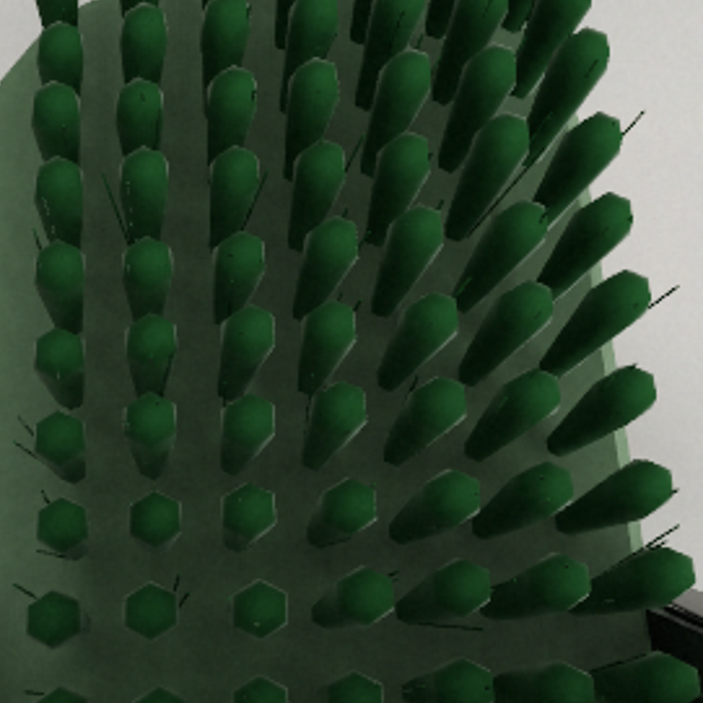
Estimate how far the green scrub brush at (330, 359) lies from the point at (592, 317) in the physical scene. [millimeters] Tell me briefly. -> Straight line: 22 millimetres.
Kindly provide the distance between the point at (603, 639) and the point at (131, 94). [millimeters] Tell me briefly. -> approx 68 millimetres
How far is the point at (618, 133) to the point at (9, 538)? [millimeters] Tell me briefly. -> Just about 68 millimetres.
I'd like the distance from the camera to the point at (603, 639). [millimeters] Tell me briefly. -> 96 millimetres from the camera.
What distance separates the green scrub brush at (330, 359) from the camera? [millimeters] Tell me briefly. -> Estimated at 85 millimetres.
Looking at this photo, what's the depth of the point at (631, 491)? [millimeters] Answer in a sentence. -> It's roughly 81 millimetres from the lens.
